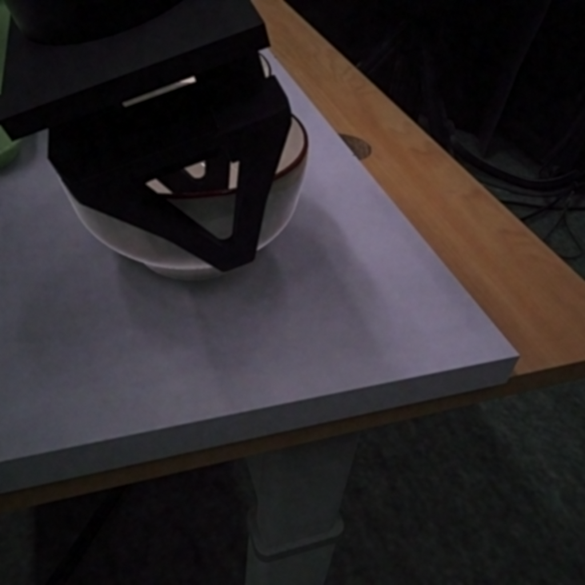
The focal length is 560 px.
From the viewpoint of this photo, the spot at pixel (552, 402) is one thousand forty-eight millimetres away.
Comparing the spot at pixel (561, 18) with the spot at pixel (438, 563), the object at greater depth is the spot at pixel (561, 18).
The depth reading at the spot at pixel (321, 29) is one thousand seven hundred fifty-eight millimetres.
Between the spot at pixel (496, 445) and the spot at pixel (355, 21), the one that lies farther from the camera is the spot at pixel (355, 21).
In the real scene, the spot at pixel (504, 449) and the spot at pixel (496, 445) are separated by thirteen millimetres, point to point.
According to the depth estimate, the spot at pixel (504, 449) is nine hundred fifty-seven millimetres from the camera.
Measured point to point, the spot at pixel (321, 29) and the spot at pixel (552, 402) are one thousand three hundred fifteen millimetres apart.
